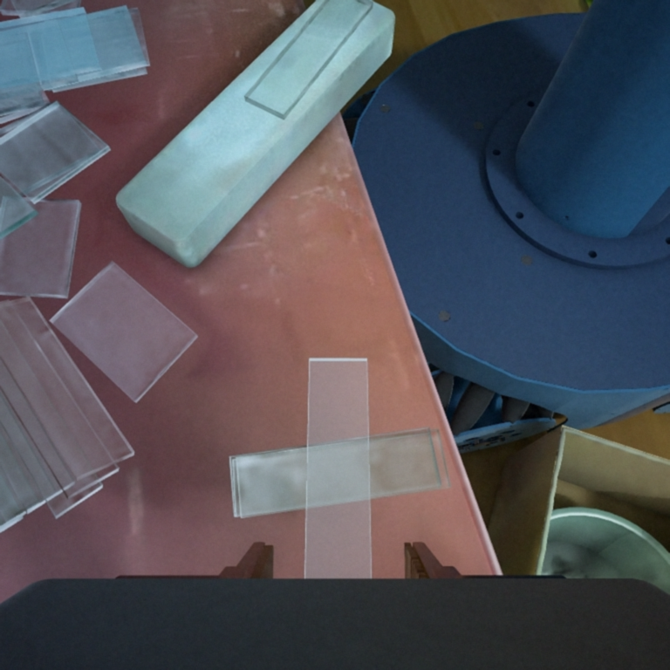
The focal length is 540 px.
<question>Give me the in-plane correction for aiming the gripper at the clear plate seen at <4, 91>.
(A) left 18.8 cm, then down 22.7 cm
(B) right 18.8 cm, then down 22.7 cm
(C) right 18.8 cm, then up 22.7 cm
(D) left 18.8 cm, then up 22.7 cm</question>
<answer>D</answer>
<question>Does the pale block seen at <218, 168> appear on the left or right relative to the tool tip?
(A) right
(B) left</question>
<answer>B</answer>
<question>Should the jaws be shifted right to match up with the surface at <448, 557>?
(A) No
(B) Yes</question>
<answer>B</answer>
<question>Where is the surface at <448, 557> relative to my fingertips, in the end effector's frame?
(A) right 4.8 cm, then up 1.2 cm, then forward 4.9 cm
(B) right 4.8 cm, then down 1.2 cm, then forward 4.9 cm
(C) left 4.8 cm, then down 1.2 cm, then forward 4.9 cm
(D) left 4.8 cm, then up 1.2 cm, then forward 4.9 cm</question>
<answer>B</answer>
